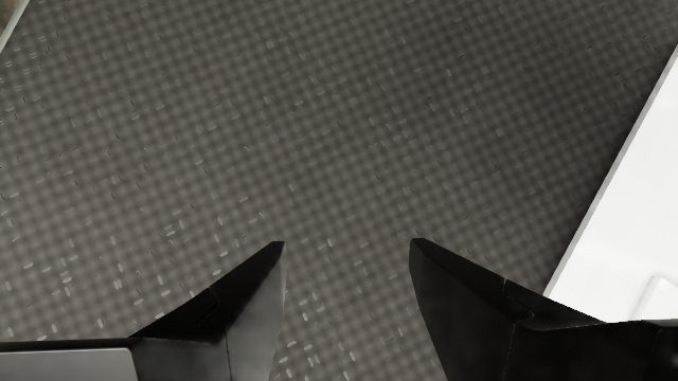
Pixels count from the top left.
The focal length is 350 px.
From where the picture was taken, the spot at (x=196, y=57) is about 0.232 m away.
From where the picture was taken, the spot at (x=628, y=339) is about 0.040 m away.
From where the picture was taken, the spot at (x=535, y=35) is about 0.244 m away.
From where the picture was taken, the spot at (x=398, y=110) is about 0.233 m away.
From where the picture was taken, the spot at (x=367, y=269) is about 0.221 m away.
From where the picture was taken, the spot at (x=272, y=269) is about 0.086 m away.
